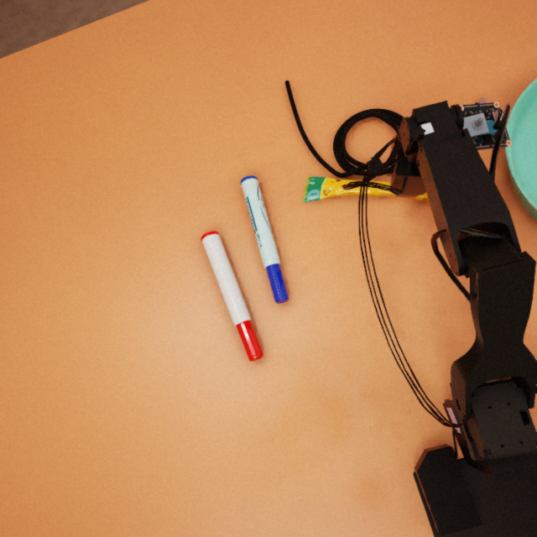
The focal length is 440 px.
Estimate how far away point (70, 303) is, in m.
0.465
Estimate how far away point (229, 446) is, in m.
0.402
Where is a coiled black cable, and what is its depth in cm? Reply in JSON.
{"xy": [340, 154], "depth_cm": 45.3}
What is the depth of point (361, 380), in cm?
39.9
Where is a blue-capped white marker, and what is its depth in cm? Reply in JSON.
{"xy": [260, 219], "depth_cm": 43.6}
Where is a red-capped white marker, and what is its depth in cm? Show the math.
Position in the image: (233, 305)
Edge pixels: (208, 232), (243, 322)
Apparent size = sqrt((243 - 208)^2 + (322 - 232)^2) = 97 px
True size: about 9.7 cm
Distance from the camera = focal length * true size / apparent size = 440 * 9.7 / 97 = 44.0 cm
